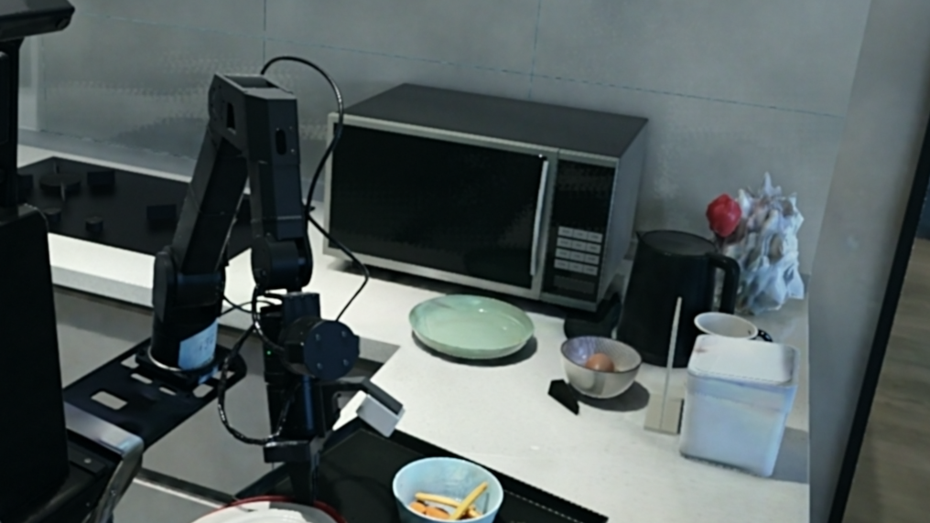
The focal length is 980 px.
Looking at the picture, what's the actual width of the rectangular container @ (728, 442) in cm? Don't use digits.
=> twelve centimetres
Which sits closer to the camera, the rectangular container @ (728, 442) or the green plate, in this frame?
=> the rectangular container
